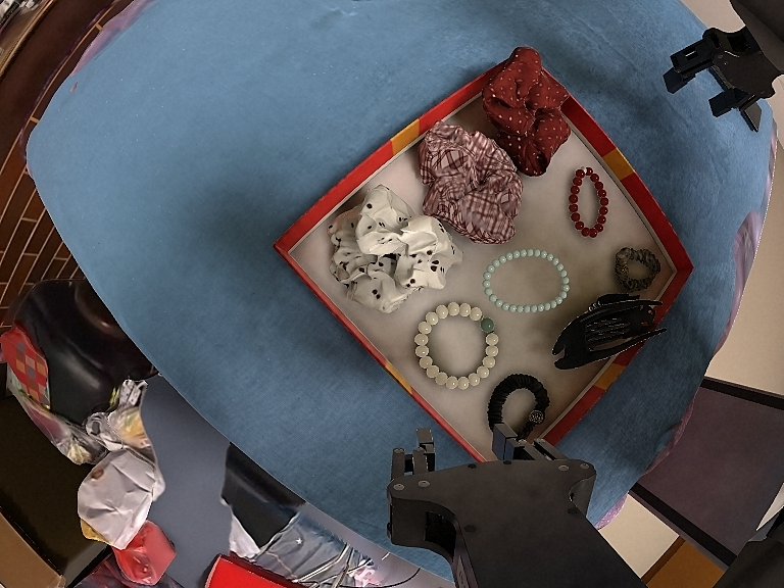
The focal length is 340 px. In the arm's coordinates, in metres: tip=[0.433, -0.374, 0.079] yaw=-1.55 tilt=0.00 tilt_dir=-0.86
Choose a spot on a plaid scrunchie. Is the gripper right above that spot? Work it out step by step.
Plaid scrunchie: pixel (488, 206)
Where the gripper would land: (441, 400)
Offset right in the picture ≈ 0.028 m
Offset up in the picture ≈ 0.147 m
Picture right, in the arm's axes = (cos(yaw), sin(yaw)) = (cos(-1.55), sin(-1.55)) = (0.021, -1.000)
Picture up, in the arm's axes = (-sin(yaw), cos(yaw)) = (1.000, 0.021)
Move = offset right × picture right + offset up × picture up = 0.028 × (0.021, -1.000) + 0.147 × (1.000, 0.021) = (0.148, -0.025) m
Goal = tip + move = (0.433, -0.374) + (0.148, -0.025) = (0.581, -0.399) m
Distance to move = √(0.148² + (-0.025)²) = 0.150 m
Lined up (within 0.02 m)? 0.150 ≥ 0.02, so no
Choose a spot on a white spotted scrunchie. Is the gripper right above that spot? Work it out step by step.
White spotted scrunchie: pixel (372, 236)
Where the gripper would land: (441, 400)
Offset right in the picture ≈ -0.053 m
Offset up in the picture ≈ 0.119 m
Picture right, in the arm's axes = (cos(yaw), sin(yaw)) = (cos(-1.55), sin(-1.55)) = (0.021, -1.000)
Picture up, in the arm's axes = (-sin(yaw), cos(yaw)) = (1.000, 0.021)
Move = offset right × picture right + offset up × picture up = -0.053 × (0.021, -1.000) + 0.119 × (1.000, 0.021) = (0.118, 0.055) m
Goal = tip + move = (0.433, -0.374) + (0.118, 0.055) = (0.551, -0.319) m
Distance to move = √(0.118² + 0.055²) = 0.130 m
Lined up (within 0.02 m)? 0.130 ≥ 0.02, so no
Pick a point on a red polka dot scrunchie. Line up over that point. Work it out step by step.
Red polka dot scrunchie: pixel (523, 86)
Where the gripper would land: (441, 400)
Offset right in the picture ≈ 0.055 m
Offset up in the picture ≈ 0.238 m
Picture right, in the arm's axes = (cos(yaw), sin(yaw)) = (cos(-1.55), sin(-1.55)) = (0.021, -1.000)
Picture up, in the arm's axes = (-sin(yaw), cos(yaw)) = (1.000, 0.021)
Move = offset right × picture right + offset up × picture up = 0.055 × (0.021, -1.000) + 0.238 × (1.000, 0.021) = (0.239, -0.050) m
Goal = tip + move = (0.433, -0.374) + (0.239, -0.050) = (0.672, -0.424) m
Distance to move = √(0.239² + (-0.050)²) = 0.244 m
Lined up already (within 0.02 m)? 0.244 ≥ 0.02, so no
